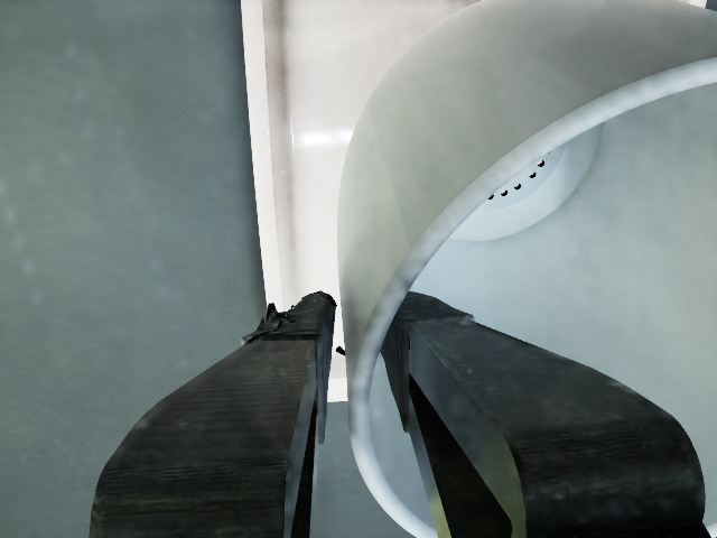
Pixel x=420, y=507 is how far from the camera? (in centimetres) Reply in plain English.
Answer: 15.4 cm or so.
Pixel x=417, y=87 is how far from the camera? (in centimetres) Reply in plain English.
Answer: 14.8 cm or so.
Pixel x=680, y=439 is how far from the camera? (in centimetres) Reply in plain English.
Answer: 7.6 cm or so.
